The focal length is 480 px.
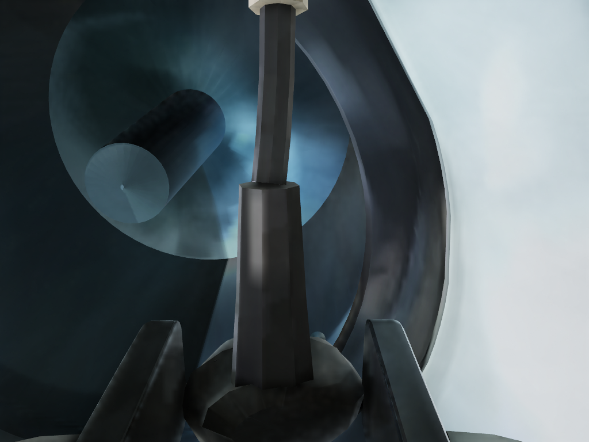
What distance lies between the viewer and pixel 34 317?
56.1 centimetres

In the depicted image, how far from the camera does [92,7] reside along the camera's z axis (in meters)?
0.690

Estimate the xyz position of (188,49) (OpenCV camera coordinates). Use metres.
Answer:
(-0.153, -0.249, 0.698)

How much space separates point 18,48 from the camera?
1.995 ft

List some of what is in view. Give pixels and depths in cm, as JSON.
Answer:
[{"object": "power plug", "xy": [278, 396], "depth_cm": 7.0}]

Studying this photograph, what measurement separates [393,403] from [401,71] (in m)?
0.240

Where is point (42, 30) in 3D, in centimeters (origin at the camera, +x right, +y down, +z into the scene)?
(-33.5, -25.3, 64.2)

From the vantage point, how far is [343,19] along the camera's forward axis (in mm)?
273

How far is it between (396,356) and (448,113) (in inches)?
8.27

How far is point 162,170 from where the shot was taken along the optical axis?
430 millimetres

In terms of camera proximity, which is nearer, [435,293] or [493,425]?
[493,425]

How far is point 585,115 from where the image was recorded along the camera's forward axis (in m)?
0.200

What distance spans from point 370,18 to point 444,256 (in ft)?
0.491

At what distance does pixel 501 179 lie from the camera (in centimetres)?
24.4

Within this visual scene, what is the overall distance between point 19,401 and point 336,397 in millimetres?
504

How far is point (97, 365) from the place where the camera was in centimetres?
55.3

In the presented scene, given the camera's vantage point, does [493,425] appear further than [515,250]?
Yes

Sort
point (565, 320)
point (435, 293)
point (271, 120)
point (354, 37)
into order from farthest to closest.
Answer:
1. point (435, 293)
2. point (354, 37)
3. point (565, 320)
4. point (271, 120)
